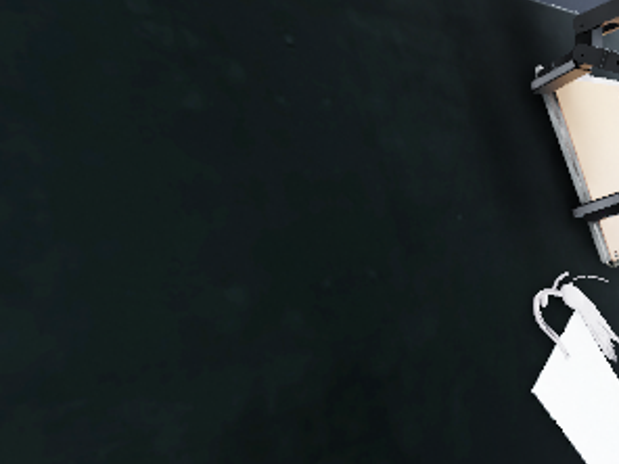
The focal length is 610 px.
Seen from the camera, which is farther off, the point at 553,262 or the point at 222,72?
The point at 553,262.
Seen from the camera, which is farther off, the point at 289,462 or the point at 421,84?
The point at 421,84.
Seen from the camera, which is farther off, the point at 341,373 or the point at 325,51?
The point at 325,51.
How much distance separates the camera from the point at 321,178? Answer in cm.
28.0 centimetres.
